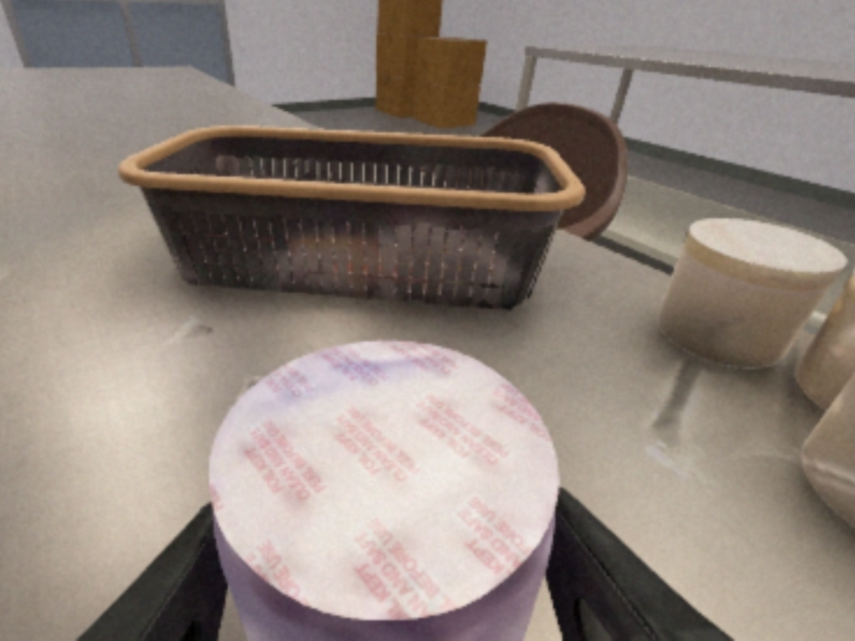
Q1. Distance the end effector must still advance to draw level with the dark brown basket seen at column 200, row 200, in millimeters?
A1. 197

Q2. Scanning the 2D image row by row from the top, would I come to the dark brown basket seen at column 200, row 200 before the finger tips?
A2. Yes

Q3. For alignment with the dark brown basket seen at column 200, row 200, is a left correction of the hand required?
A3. Yes

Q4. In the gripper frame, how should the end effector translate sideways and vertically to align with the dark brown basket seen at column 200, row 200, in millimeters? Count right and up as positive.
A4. [-102, 15]

